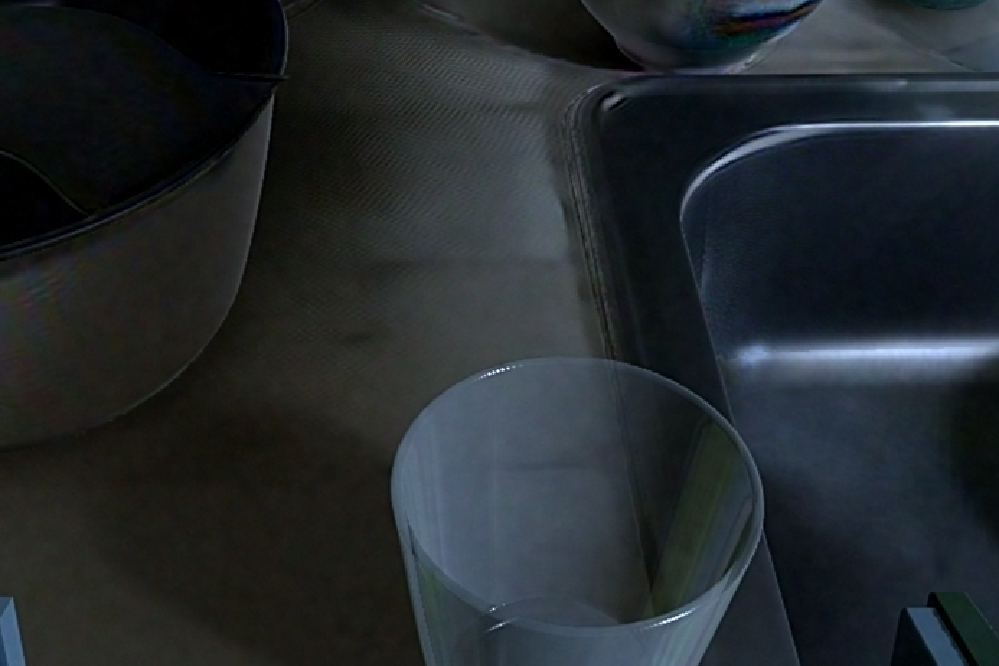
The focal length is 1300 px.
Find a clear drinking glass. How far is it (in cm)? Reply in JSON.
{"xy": [604, 496], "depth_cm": 33.6}
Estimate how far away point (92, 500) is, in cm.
39.4
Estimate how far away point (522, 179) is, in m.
0.51
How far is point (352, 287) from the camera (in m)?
0.46
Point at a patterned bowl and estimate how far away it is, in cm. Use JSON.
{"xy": [720, 38], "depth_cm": 51.8}
